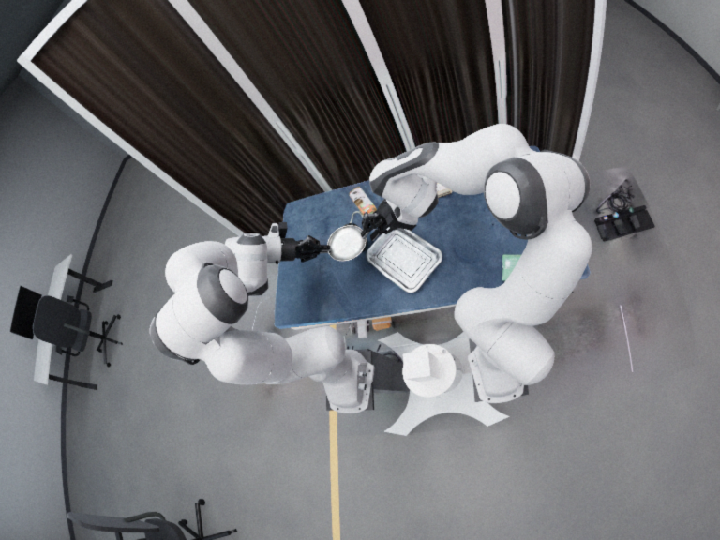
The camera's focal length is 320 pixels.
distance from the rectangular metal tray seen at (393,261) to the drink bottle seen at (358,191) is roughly 0.333 metres
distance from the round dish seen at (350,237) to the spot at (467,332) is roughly 0.568 metres
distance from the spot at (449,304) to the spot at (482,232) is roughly 0.287 metres
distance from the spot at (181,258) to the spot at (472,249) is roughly 0.907 metres
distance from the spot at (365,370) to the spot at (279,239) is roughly 0.511 metres
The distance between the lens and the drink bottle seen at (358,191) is 1.278 metres.
